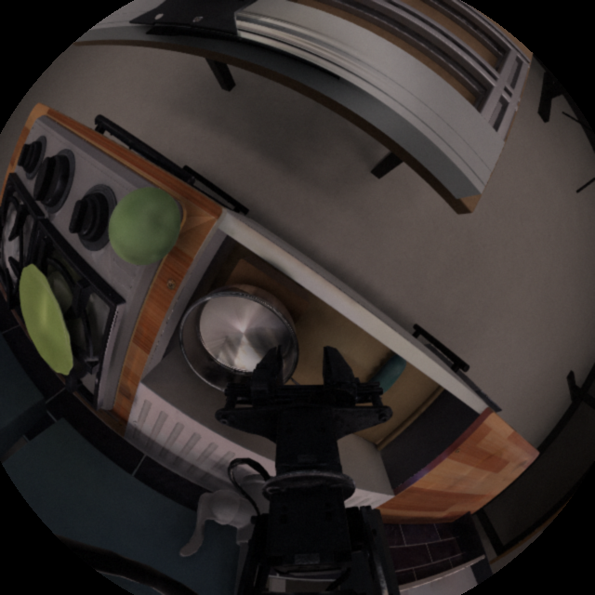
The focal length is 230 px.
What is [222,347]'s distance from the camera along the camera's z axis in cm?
20.8

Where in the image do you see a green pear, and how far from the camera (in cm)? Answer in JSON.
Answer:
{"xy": [139, 230], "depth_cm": 8.5}

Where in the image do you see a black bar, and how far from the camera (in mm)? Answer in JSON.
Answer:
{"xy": [185, 172], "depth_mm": 178}

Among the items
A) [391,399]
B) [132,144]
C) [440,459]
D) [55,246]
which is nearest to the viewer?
[55,246]

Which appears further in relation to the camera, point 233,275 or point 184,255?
point 233,275

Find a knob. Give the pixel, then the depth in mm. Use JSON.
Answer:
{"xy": [96, 206], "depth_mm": 106}

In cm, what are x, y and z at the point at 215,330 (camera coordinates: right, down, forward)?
(-7.4, 3.0, 20.1)

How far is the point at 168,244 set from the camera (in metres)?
0.102

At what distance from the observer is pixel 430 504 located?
0.221 metres

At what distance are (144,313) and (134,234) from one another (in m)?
0.085

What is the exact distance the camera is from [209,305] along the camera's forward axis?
19.3cm

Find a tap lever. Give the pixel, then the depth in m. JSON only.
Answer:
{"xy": [219, 507], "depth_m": 0.134}

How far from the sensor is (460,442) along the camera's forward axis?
0.185 meters

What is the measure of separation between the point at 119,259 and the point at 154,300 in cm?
3.9

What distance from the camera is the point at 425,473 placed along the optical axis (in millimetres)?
196

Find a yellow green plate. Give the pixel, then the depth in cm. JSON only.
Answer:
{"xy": [42, 305], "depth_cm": 11.2}

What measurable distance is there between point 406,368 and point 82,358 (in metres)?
0.340

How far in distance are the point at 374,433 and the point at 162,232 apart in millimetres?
354

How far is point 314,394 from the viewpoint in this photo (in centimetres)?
12.2

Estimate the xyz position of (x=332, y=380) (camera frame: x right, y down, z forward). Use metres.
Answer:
(0.020, 0.049, 0.130)

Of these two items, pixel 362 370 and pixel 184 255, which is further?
pixel 362 370

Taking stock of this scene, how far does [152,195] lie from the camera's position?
0.288 ft
